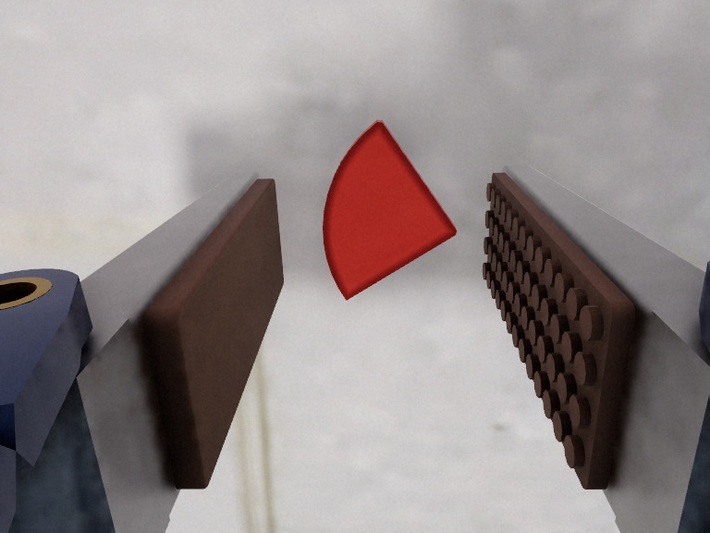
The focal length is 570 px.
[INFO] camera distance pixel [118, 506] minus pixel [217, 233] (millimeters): -26
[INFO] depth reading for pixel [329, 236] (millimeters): 109
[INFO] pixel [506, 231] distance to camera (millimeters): 87
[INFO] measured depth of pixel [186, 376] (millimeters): 52
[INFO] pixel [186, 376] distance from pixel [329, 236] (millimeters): 60
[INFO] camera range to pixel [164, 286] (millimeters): 55
